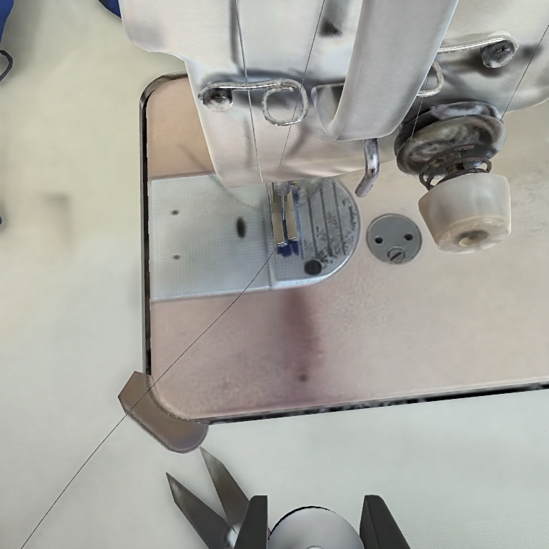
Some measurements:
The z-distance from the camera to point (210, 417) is 0.228m.
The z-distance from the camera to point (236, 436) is 0.223m.
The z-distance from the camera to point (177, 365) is 0.236m.
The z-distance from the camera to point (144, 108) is 0.291m.
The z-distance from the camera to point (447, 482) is 0.215m.
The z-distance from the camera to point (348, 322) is 0.241m.
